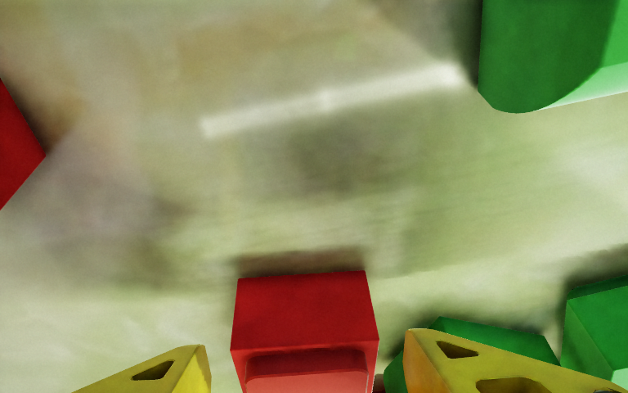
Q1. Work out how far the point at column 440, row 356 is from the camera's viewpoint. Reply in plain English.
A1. Looks like 7.2 centimeters.

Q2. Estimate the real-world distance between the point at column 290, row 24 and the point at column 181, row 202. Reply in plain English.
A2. They're about 4.2 centimeters apart.

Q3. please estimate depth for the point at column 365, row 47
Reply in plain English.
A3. Close to 6.4 centimeters.

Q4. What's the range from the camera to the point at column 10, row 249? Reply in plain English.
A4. It's roughly 8.8 centimeters from the lens.

